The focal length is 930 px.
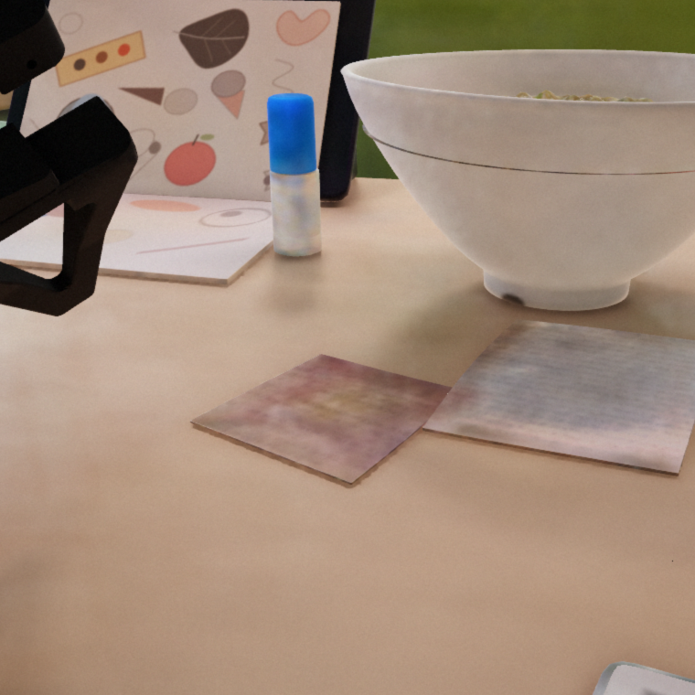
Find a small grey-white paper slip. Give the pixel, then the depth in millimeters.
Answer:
(527,386), 350 millimeters

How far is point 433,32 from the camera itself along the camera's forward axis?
46.54 inches

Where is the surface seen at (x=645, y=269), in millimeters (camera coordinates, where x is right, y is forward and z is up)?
(134, 414, 35)

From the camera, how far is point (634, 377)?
1.165ft

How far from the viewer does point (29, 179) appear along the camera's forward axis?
22.4cm

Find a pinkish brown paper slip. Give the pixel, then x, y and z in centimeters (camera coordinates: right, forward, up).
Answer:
(305, 416), at (-1.5, 33.1, -2.5)

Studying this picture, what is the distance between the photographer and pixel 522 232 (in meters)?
0.383

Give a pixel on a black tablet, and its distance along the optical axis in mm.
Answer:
[338, 162], 616 mm

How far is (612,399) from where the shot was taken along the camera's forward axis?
0.338 m

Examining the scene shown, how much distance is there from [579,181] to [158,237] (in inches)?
10.69

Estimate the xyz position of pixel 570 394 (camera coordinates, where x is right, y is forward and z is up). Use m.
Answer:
(0.083, 0.342, -0.018)

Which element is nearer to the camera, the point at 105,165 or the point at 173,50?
the point at 105,165

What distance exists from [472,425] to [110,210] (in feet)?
0.461

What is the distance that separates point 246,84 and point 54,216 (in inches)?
6.28

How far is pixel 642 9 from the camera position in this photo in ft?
3.666

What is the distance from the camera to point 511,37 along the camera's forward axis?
3.814 feet

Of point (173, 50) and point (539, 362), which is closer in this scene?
point (539, 362)

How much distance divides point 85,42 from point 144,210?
16.6 cm

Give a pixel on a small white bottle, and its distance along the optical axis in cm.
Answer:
(302, 225), 50.4 cm

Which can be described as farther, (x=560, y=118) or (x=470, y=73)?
(x=470, y=73)

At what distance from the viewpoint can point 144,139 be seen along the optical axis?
64.7 cm

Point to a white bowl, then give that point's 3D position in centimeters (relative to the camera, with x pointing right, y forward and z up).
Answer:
(592, 202), at (9.5, 35.8, 5.6)
